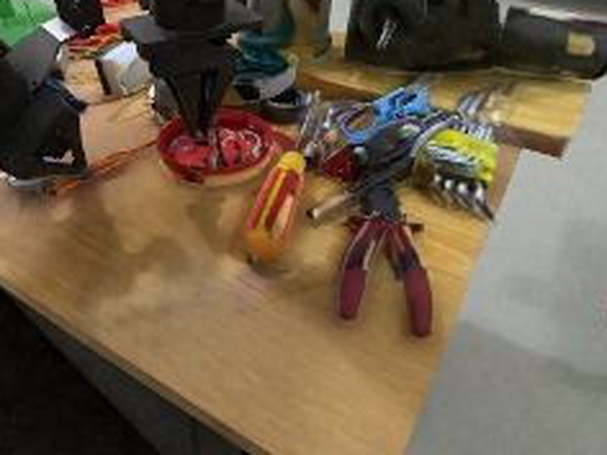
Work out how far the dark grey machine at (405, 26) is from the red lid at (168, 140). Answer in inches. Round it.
~11 in
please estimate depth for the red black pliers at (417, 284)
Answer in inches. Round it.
~14 in
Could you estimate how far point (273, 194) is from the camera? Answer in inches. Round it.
~15 in
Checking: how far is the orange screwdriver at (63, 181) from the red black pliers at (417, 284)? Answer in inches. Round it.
~12 in
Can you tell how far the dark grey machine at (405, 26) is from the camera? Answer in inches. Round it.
~22 in
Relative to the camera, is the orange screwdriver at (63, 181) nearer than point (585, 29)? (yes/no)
yes
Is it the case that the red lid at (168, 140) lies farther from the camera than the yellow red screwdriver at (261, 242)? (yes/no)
yes
